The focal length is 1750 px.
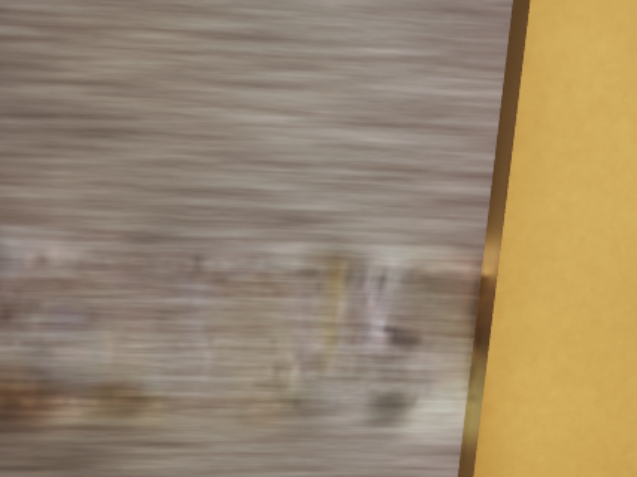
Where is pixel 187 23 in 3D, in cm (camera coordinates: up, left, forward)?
(18.8, 11.5, 153.0)

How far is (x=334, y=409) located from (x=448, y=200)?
226 millimetres

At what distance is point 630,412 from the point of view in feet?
5.667

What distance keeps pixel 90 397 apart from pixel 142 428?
0.058 m

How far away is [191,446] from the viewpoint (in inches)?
64.74

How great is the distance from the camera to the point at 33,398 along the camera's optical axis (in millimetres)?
1602

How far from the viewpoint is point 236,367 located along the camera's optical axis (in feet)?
5.348

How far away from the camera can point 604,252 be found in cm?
167.3

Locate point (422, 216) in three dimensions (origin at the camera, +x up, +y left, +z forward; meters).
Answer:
(0.020, -0.097, 1.622)

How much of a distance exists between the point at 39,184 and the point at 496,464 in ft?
1.729

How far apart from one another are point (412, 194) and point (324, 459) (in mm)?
271

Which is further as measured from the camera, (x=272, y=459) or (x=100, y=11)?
(x=272, y=459)

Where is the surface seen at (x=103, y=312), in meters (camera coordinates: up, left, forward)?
(-0.067, 0.195, 1.591)

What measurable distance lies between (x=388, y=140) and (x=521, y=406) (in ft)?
1.001

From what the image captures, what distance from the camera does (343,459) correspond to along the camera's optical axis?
1677mm

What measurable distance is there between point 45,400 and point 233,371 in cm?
17.5

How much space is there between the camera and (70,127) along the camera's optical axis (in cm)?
153.7

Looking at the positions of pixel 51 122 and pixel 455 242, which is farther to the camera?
pixel 455 242

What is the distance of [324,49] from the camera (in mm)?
1559

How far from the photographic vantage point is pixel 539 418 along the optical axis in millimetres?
1711

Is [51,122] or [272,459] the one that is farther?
[272,459]
